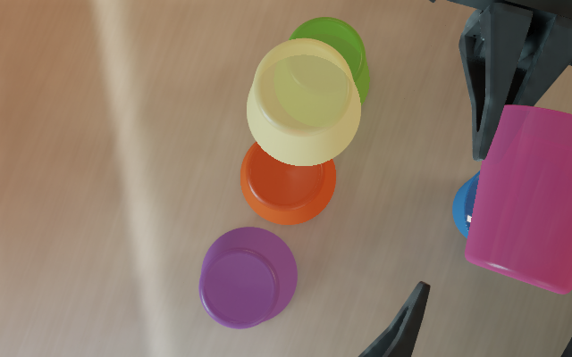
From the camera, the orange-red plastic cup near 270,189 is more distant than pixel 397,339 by 11.5 cm.
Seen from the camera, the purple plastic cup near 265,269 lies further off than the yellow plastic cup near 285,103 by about 8.0 cm.
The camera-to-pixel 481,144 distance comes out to 33.4 cm.
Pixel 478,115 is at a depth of 34.9 cm.
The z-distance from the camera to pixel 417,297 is 32.7 cm.
